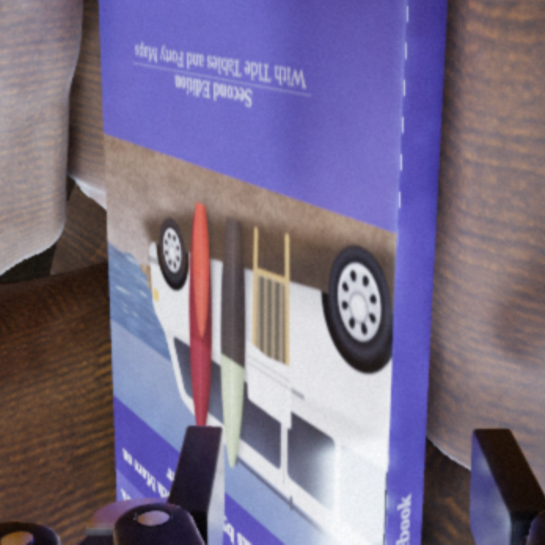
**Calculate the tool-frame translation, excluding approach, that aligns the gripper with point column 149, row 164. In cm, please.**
Left by 5.3 cm and up by 4.6 cm.

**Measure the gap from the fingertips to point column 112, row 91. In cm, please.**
16.3 cm.

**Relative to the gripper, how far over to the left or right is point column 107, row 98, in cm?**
Left by 7.0 cm.

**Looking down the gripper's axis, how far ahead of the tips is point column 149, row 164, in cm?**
11.2 cm.

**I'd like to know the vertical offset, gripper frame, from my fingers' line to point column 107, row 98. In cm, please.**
Up by 6.4 cm.

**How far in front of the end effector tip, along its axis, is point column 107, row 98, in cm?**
13.6 cm.

